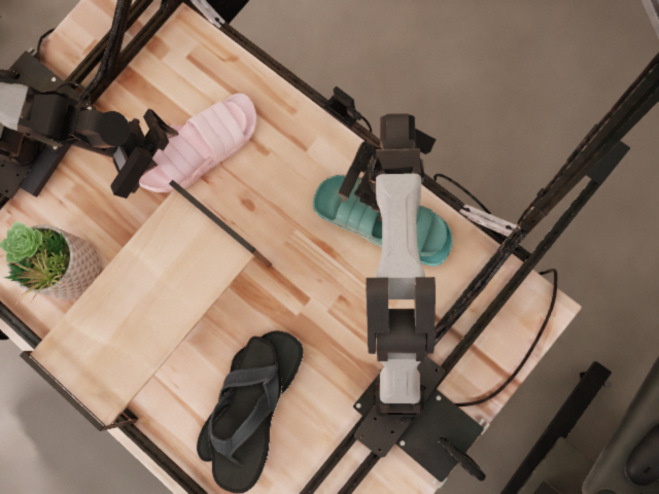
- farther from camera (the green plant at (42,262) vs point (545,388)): point (545,388)
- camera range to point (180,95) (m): 1.5
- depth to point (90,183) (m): 1.5
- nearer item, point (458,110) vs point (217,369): point (217,369)
